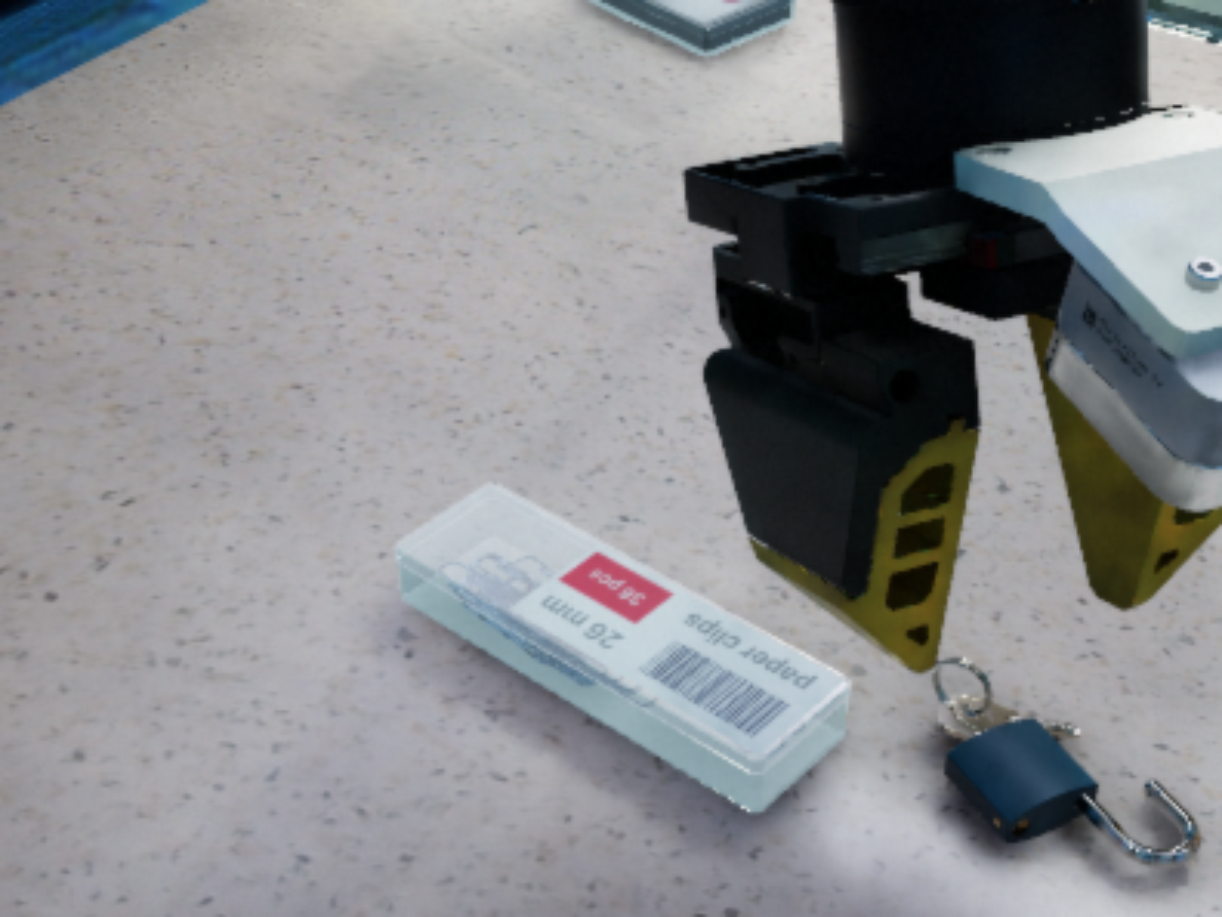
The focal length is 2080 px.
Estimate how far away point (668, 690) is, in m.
0.47
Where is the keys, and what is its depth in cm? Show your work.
Pixel: (958, 711)
Opposite edges: (941, 726), (990, 683)
Apparent size = √((990 - 941)² + (726 - 683)²) = 65 px
Physical size ≈ 1.6 cm
Depth = focal length × physical size / apparent size = 2080 × 1.6 / 65 = 51.2 cm
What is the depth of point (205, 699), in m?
0.49
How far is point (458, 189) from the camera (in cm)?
67.9
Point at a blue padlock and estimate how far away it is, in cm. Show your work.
Pixel: (1019, 761)
Opposite edges: (955, 747), (1183, 864)
Apparent size = √((1183 - 955)² + (864 - 747)²) = 256 px
Physical size ≈ 5.6 cm
Depth = focal length × physical size / apparent size = 2080 × 5.6 / 256 = 45.5 cm
